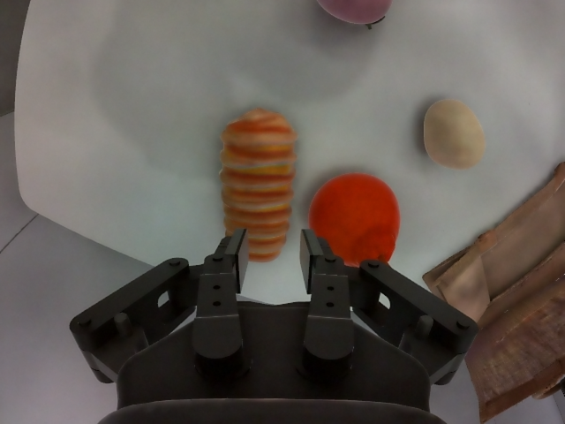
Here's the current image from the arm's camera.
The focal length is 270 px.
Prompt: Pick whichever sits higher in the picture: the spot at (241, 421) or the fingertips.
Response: In the picture, the fingertips appear higher than the spot at (241, 421).

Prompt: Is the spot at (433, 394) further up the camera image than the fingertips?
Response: No.

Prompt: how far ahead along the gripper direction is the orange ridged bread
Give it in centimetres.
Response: Along the gripper's pointing direction, the orange ridged bread lies ahead of the fingertips by 6.4 cm.

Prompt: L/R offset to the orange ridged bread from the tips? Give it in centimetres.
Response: To be in line with the orange ridged bread, the fingertips should slide 1.6 cm to the left.

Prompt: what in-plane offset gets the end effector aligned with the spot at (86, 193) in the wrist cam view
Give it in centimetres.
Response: Before approaching the spot at (86, 193), the arm must first move 21.7 cm to the left and 1.2 cm up.

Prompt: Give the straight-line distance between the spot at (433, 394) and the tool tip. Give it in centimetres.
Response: The spot at (433, 394) is located 37.4 cm from the end effector's fingertips.

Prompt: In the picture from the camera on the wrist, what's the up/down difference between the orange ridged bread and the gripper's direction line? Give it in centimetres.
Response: Viewed through the wrist-mounted camera, the orange ridged bread is displaced vertically from the gripper's boresight by 1.4 cm up.

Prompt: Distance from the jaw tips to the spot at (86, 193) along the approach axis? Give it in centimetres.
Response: The fingertips would draw even with the spot at (86, 193) after a forward move of 10.7 cm.

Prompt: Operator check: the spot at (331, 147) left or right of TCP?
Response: The side of the gripper that the spot at (331, 147) is on is the right.

